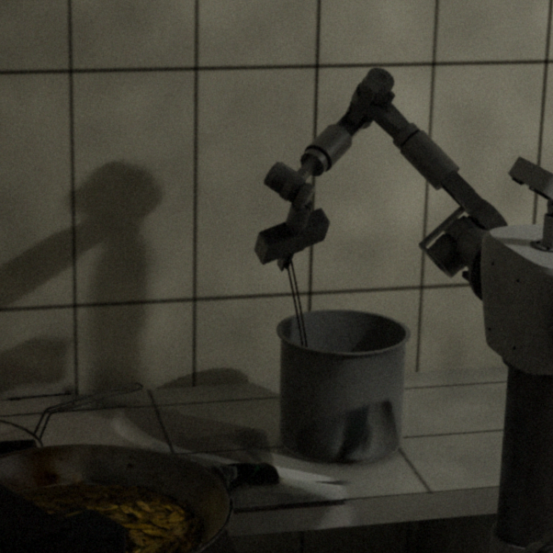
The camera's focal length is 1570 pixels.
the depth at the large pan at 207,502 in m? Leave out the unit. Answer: 3.17
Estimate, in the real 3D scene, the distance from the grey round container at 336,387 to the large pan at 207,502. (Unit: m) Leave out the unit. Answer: 0.65
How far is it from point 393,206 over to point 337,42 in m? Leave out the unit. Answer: 0.48
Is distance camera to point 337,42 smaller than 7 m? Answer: yes
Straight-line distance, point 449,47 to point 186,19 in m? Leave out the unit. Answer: 0.71
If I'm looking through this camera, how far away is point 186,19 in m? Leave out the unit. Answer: 3.93
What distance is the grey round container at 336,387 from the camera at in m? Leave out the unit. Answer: 3.73
